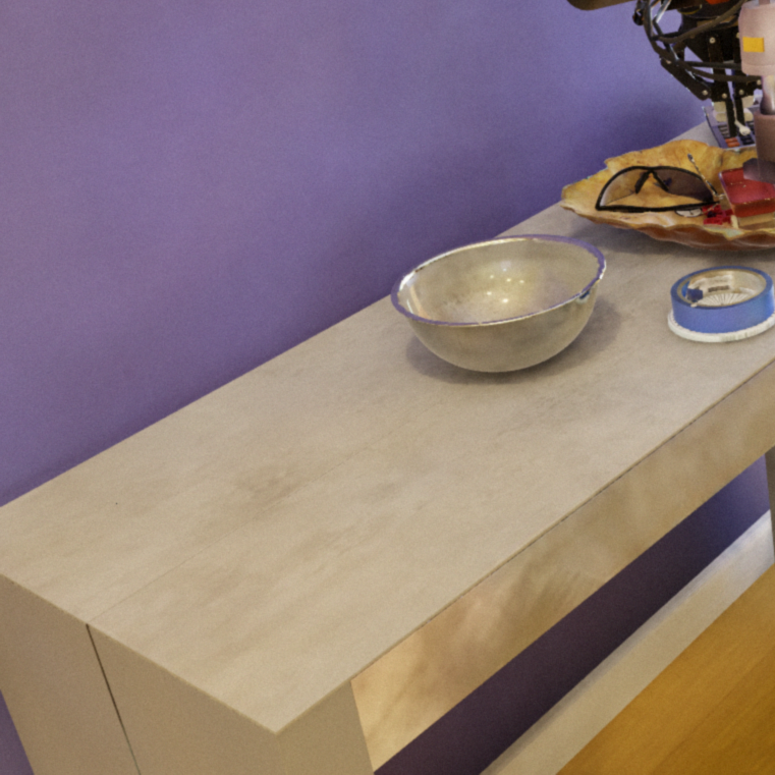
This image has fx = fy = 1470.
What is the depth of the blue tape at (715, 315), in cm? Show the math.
Real size ≈ 9.2 cm
Edge pixels: (672, 305), (773, 293)
Apparent size = √((773 - 672)² + (305 - 293)²) = 102 px
Depth = focal length · real size / apparent size = 1470 · 9.2 / 102 = 132.6 cm
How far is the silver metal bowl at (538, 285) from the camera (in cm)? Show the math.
Real size ≈ 17.2 cm
Edge pixels: (407, 321), (597, 287)
Apparent size = √((597 - 407)² + (321 - 287)²) = 193 px
Depth = focal length · real size / apparent size = 1470 · 17.2 / 193 = 131.0 cm
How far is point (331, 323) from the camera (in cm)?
151.6
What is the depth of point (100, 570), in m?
1.145
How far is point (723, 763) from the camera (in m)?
1.931
